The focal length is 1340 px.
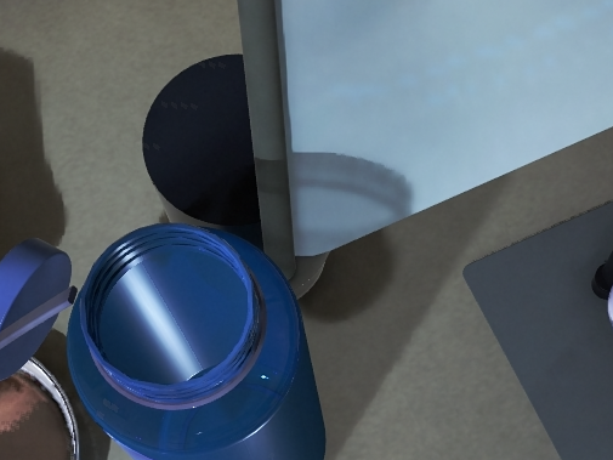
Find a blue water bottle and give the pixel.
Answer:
(165, 344)

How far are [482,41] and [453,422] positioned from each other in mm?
260

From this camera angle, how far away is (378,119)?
0.58m

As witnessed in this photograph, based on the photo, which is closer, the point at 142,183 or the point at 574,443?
the point at 574,443

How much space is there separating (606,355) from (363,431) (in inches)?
5.63

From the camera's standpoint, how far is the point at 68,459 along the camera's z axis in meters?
0.75

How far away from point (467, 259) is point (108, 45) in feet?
0.85

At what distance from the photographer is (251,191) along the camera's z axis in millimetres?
615

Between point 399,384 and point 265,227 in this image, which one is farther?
point 399,384

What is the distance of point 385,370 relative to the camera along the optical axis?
0.76 metres

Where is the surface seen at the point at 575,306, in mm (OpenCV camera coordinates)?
(153, 43, 757)

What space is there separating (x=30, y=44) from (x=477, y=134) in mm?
341

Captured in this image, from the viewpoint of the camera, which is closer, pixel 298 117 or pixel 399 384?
pixel 298 117

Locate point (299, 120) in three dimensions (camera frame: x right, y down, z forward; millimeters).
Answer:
(-3, -45, 561)

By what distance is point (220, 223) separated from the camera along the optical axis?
24.05 inches

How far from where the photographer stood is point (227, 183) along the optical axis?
2.025 feet

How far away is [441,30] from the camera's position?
0.55m

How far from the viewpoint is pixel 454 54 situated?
56.5 cm
